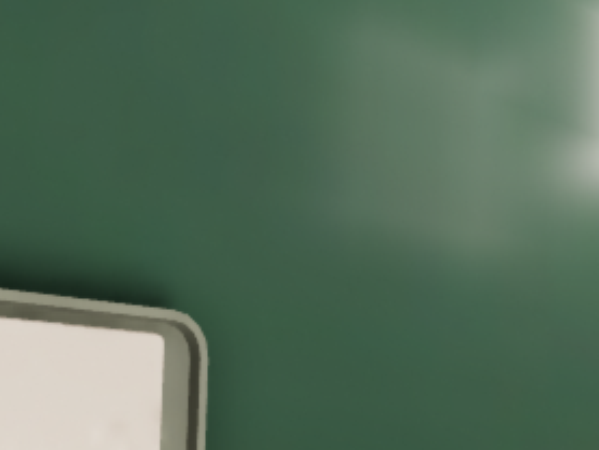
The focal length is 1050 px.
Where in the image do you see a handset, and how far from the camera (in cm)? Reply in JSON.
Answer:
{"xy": [59, 422], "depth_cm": 18.9}

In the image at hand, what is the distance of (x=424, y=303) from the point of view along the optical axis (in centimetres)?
27.8

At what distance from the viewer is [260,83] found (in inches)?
9.90

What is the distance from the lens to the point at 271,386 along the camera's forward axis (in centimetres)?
24.0

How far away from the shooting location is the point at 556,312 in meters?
0.315

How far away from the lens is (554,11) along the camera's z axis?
333 millimetres

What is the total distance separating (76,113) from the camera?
0.218m

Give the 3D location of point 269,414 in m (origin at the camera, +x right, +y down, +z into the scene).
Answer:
(-0.007, 0.044, 0.239)

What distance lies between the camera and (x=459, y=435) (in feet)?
0.917

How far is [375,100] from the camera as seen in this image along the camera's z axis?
276 mm
